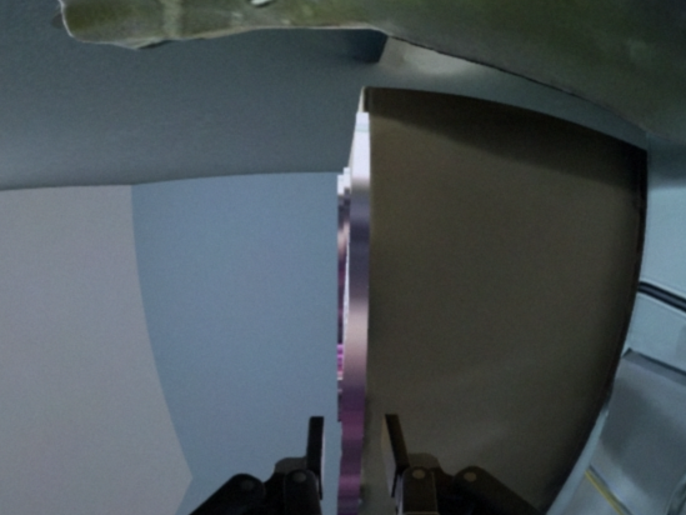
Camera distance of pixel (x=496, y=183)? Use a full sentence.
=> Pixel (x=496, y=183) has a depth from the camera of 126 mm.
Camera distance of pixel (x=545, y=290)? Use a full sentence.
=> Pixel (x=545, y=290) has a depth from the camera of 137 mm.
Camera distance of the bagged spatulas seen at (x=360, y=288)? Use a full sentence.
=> The bagged spatulas seen at (x=360, y=288) has a depth from the camera of 105 mm.
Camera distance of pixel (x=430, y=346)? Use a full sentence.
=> Pixel (x=430, y=346) has a depth from the camera of 142 mm.
